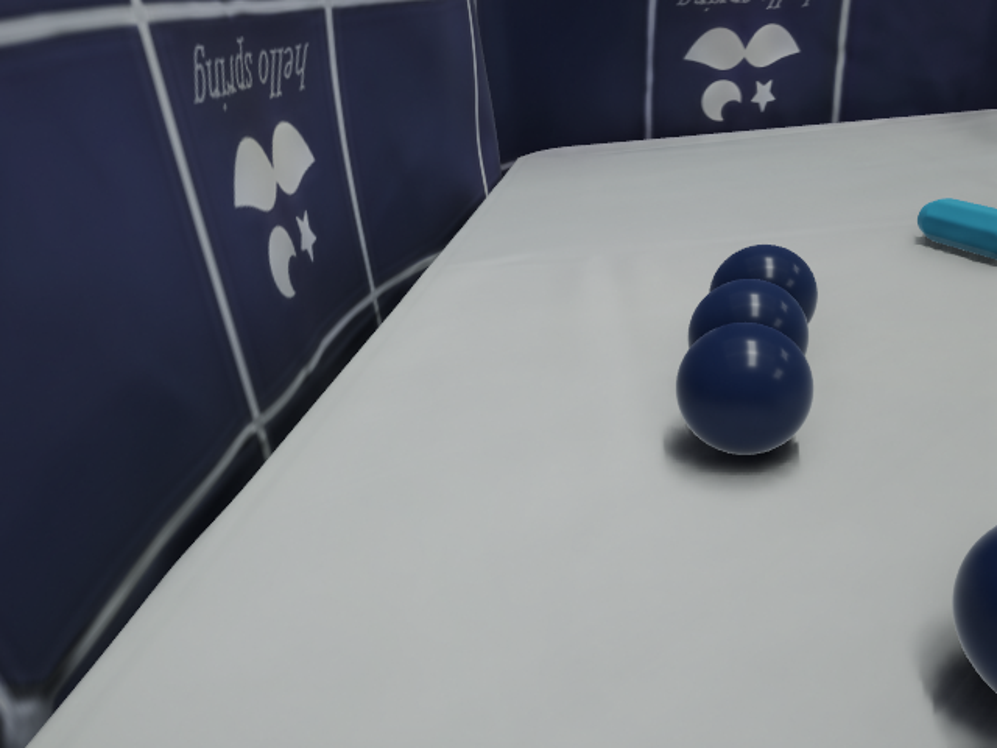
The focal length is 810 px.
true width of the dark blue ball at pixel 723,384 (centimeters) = 3.3
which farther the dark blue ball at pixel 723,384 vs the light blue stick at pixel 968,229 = light blue stick
